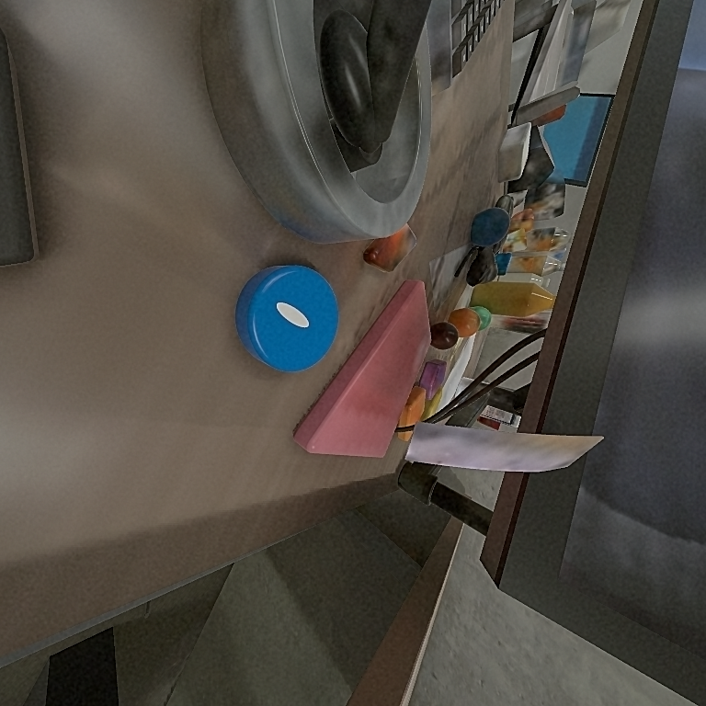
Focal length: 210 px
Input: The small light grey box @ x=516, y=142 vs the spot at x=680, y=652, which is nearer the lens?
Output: The spot at x=680, y=652.
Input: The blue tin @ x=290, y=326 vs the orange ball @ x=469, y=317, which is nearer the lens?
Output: The blue tin.
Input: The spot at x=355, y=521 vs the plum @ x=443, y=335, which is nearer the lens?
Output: The plum @ x=443, y=335.
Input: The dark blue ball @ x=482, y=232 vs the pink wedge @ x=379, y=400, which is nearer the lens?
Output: The pink wedge.
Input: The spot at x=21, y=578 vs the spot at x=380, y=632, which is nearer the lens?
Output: The spot at x=21, y=578.
